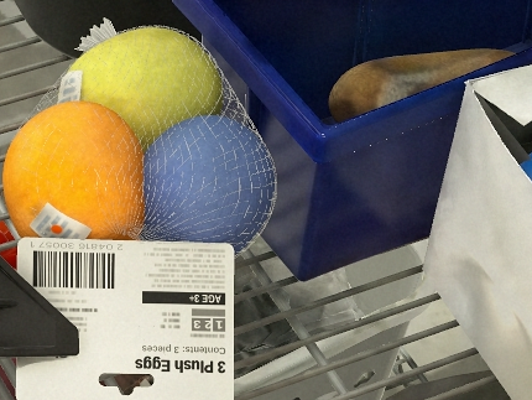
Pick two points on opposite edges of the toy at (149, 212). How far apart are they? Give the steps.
True size ≈ 12.5 cm
Endpoints: (7, 210), (270, 214)
Size in pixels = √((270 - 7)² + (214 - 210)²) = 263 px
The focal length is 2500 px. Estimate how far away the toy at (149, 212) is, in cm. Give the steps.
Distance = focal length · true size / size in pixels = 2500 · 12.5 / 263 = 118.8 cm
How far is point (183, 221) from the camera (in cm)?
114.4
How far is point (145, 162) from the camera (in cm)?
116.5
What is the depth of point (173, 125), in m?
1.190
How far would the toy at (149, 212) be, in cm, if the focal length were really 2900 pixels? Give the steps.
Distance = focal length · true size / size in pixels = 2900 · 12.5 / 263 = 137.8 cm
